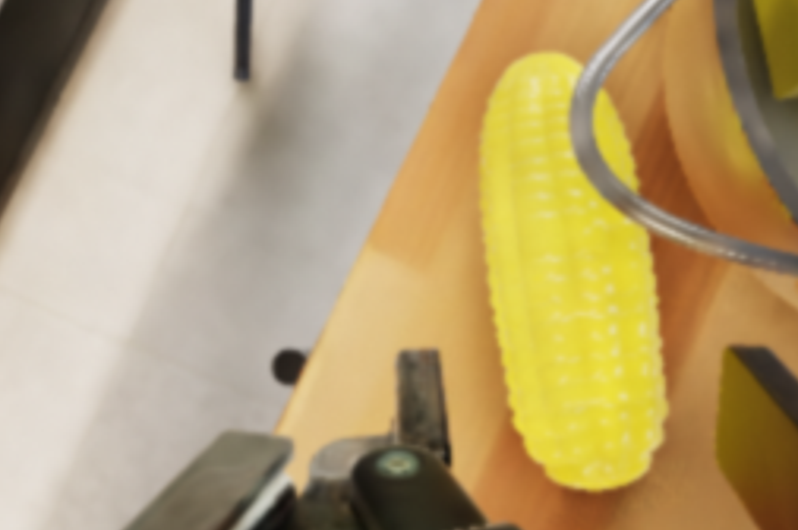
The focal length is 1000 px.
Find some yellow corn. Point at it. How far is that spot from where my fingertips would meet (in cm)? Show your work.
Where the fingertips would meet: at (576, 389), depth ≈ 16.9 cm
Yellow corn: at (581, 323), depth ≈ 19.6 cm
Ahead = object depth − fingertip depth = 19.6 − 16.9 = 2.7 cm
Right of the fingertips ≈ 0.7 cm
Down from the fingertips ≈ -0.9 cm
Total distance = √(ahead² + right² + down²) = √(2.7² + 0.7² + (-0.9)²) = 2.9 cm
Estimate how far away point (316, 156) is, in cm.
82.0
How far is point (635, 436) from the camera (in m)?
0.20
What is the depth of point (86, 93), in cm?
83.4
